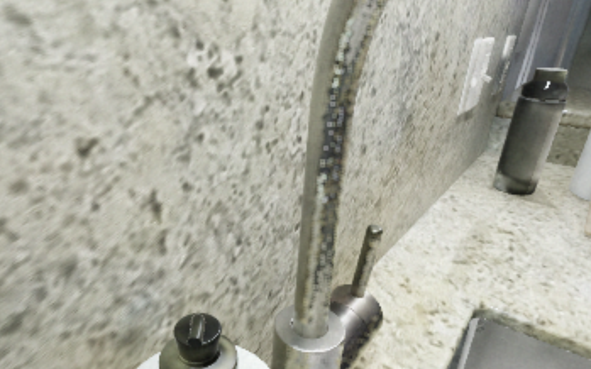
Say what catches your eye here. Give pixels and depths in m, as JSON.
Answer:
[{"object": "flask", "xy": [515, 165], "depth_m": 0.802}, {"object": "faucet handle", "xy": [353, 295], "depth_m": 0.347}]

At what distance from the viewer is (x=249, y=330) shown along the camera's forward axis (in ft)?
1.013

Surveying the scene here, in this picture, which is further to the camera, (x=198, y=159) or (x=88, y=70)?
(x=198, y=159)

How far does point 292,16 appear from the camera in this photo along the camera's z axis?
0.840 ft

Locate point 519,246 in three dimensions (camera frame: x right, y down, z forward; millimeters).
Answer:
(311, 94, 636)

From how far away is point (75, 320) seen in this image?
0.168m

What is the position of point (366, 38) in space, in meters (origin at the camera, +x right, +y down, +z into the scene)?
(0.028, -0.064, 0.193)

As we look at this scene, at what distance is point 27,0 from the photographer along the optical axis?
0.127m

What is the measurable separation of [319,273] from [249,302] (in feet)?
0.255

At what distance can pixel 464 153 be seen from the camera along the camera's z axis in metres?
0.868

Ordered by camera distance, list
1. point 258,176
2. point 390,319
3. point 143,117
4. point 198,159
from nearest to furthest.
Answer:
point 143,117, point 198,159, point 258,176, point 390,319

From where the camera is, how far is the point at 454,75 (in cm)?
62.8

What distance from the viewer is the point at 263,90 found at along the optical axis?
0.249 meters

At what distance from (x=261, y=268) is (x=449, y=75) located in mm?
435

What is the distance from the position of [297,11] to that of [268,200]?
12.2 cm

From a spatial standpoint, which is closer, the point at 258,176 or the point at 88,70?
the point at 88,70

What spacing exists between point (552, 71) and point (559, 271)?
0.350 metres

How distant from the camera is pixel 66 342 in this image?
0.547 ft
